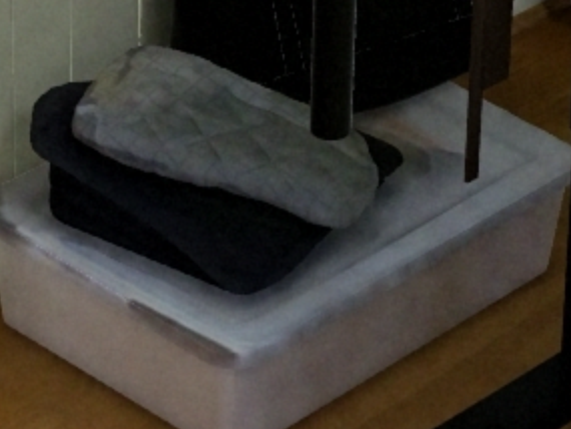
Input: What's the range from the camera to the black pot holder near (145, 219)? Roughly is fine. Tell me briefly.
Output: Depth: 4.2m.
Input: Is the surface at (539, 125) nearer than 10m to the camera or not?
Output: Yep.
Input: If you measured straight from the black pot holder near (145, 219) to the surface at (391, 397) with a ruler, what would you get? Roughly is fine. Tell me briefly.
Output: They're about 0.3m apart.
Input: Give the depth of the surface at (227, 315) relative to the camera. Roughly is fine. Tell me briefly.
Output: The surface at (227, 315) sits about 4.2m away.
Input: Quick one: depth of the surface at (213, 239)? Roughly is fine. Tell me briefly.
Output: It's 4.2m away.
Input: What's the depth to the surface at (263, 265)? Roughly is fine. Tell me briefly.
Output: Around 4.2m.
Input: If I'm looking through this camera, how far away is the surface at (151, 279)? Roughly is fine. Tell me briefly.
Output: Somewhere near 4.2m.
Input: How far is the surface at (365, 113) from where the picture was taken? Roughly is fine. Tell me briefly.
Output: The camera is 4.5m from the surface at (365, 113).
